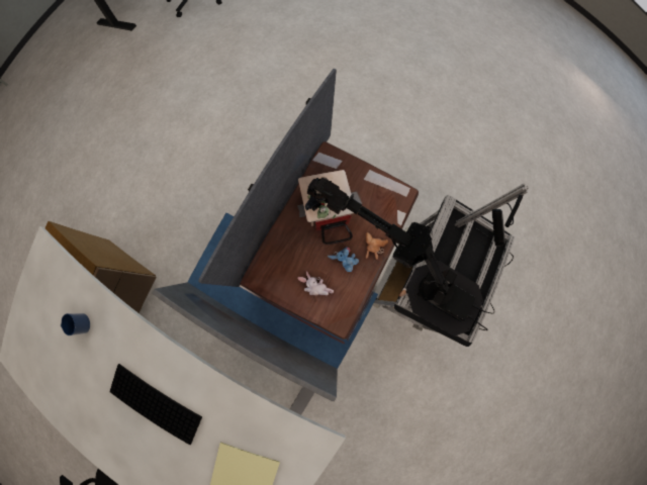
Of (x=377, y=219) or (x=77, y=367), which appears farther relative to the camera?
(x=77, y=367)

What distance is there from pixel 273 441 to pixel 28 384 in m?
1.17

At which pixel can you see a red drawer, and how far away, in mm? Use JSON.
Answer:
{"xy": [322, 226], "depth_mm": 1001}

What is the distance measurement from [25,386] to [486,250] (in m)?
2.09

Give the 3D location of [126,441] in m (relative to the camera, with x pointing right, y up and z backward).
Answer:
(-0.740, -0.748, -0.836)

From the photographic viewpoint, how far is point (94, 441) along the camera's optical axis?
824mm

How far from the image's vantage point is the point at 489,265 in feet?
3.48

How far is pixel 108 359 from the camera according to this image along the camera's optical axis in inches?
34.98

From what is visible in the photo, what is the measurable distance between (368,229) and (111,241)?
64.19 inches

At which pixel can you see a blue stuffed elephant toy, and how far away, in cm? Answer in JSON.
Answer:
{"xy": [349, 261], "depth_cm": 100.2}

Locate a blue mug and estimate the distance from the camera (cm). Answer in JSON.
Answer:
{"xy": [82, 323], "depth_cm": 85.5}

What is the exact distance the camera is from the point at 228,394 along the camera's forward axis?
0.89 m

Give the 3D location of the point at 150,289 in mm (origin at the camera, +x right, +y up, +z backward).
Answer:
(-1017, -276, -1615)

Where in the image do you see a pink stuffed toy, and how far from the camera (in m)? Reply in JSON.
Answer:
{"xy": [320, 288], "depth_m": 0.982}

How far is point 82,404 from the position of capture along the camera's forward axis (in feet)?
2.79

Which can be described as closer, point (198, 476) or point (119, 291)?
point (198, 476)

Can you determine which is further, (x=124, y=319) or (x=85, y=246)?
(x=85, y=246)

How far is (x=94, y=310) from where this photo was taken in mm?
915

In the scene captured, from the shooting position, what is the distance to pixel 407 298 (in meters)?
1.00

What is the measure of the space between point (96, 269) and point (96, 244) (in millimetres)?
413

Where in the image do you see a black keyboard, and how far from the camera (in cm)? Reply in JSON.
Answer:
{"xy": [164, 414], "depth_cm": 85.1}

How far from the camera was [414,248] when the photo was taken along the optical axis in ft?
2.29
